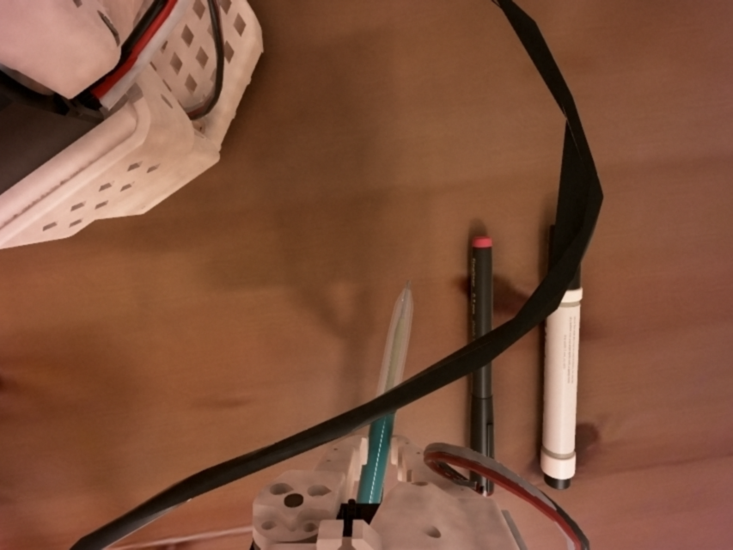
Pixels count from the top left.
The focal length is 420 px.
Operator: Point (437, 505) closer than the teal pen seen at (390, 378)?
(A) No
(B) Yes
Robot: (B) Yes
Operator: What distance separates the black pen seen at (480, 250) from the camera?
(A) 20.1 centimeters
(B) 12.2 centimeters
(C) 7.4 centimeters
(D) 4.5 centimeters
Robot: (A) 20.1 centimeters
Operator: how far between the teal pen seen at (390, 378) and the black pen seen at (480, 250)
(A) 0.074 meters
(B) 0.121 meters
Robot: (A) 0.074 meters
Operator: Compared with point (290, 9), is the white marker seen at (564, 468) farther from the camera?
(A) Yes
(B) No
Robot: (A) Yes
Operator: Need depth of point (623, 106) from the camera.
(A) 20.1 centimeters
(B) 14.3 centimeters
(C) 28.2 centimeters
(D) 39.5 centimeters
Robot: (A) 20.1 centimeters
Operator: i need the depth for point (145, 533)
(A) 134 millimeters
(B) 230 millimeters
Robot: (B) 230 millimeters
